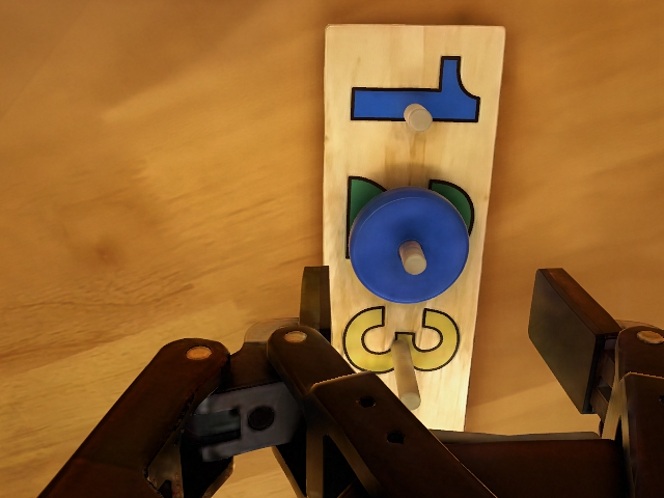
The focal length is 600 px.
> what depth is the blue disk near [370, 238] at
188 mm
> Tell me the distance from the viewpoint to the point at [45, 491].
80 mm
> the camera and the point at [283, 371] more than 65 mm apart? Reply YES or NO.
YES
> depth from camera for the point at [564, 27]
188 mm
> Please estimate how far the point at [305, 412] lies from the blue disk near [370, 238].
93 mm
> The point at [160, 237] — depth?
209 mm
> Checking: how far is the point at [305, 412] from my camera right now?
102 mm
> Range to the point at [159, 128]?
196 mm
